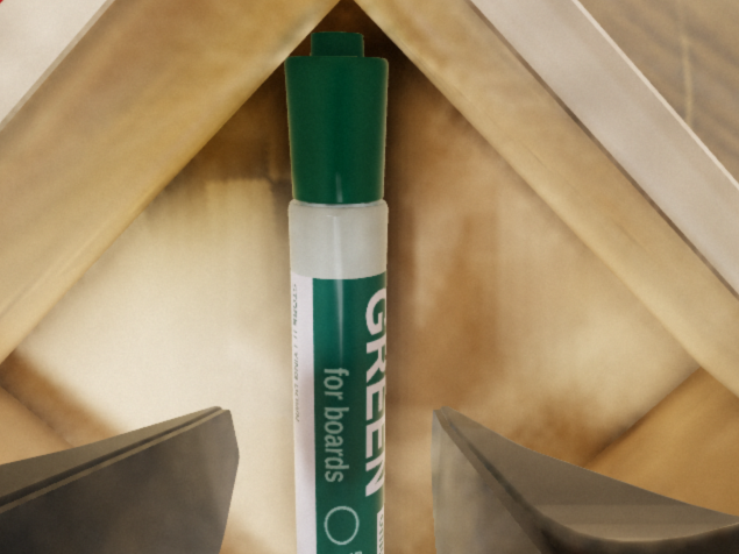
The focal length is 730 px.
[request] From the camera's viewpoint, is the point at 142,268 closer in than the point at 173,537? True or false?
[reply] False
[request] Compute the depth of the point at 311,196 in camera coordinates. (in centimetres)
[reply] 12.2 centimeters
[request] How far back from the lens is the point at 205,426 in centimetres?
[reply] 9.4 centimeters
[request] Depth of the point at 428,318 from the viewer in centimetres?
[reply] 14.3 centimeters
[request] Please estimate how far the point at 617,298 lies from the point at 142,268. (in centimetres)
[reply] 9.3 centimeters
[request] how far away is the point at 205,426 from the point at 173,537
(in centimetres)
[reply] 1.5 centimeters
